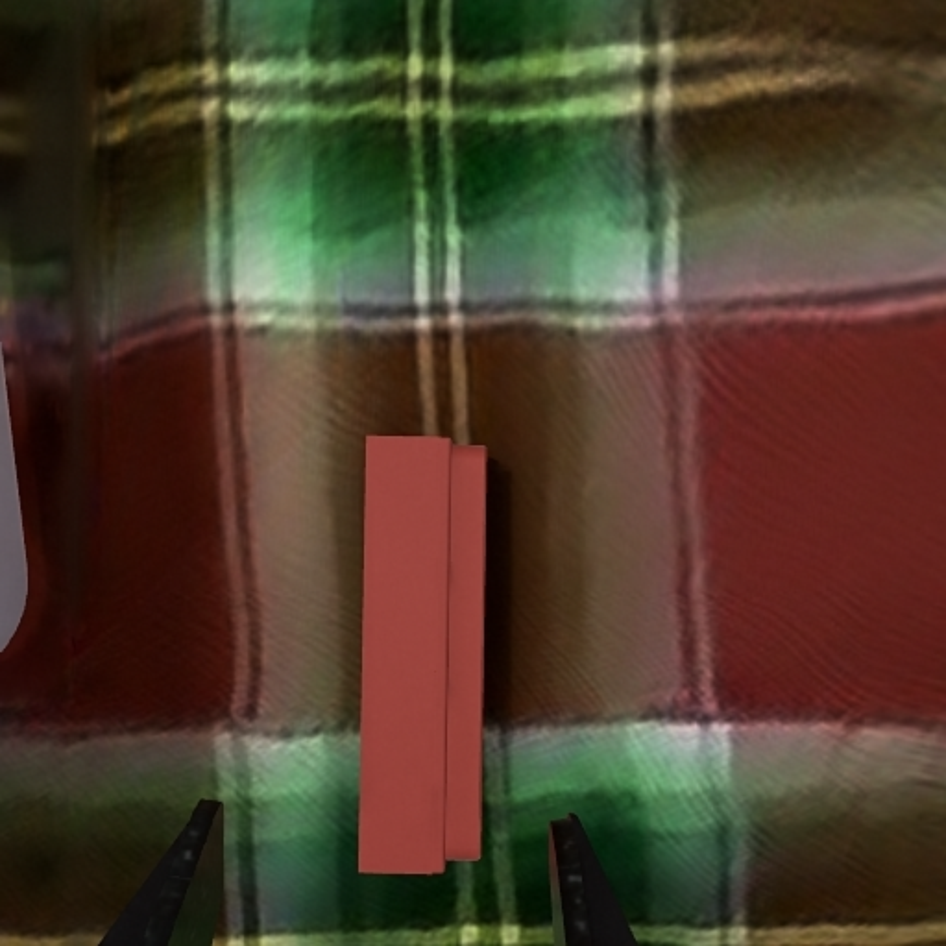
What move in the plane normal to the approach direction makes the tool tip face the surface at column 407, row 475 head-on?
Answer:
right 1 millimeter and up 28 millimeters
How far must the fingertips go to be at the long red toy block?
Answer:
22 millimeters
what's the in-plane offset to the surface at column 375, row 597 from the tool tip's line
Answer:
left 4 millimeters and up 12 millimeters
